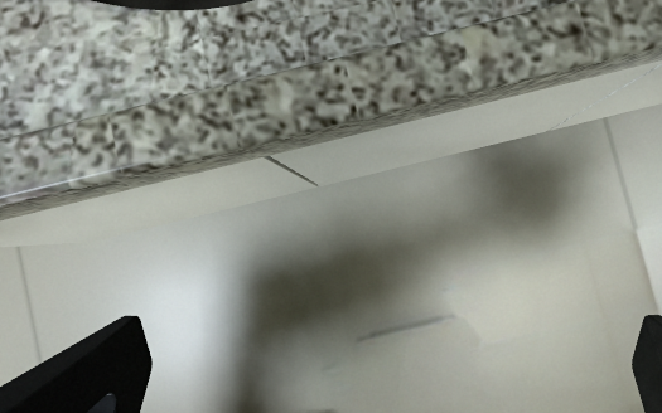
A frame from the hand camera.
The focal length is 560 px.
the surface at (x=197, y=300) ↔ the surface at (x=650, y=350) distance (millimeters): 1029
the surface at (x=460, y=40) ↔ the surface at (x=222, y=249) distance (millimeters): 893
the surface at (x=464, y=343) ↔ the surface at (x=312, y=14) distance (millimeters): 875
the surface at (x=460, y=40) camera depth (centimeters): 23.1
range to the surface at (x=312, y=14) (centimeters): 25.7
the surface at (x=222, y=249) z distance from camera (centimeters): 107.3
